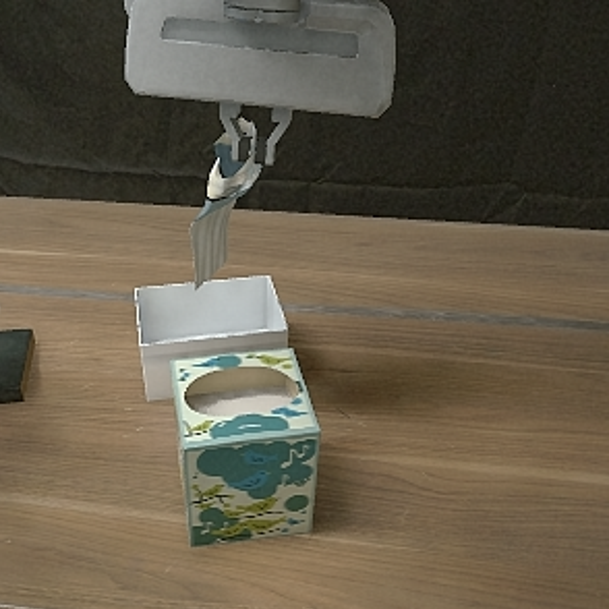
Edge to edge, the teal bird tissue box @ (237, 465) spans 0.112 m.
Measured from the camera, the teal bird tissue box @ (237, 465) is 0.573 m away.
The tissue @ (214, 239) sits 0.643 m from the camera.
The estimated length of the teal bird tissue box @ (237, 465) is 0.167 m.
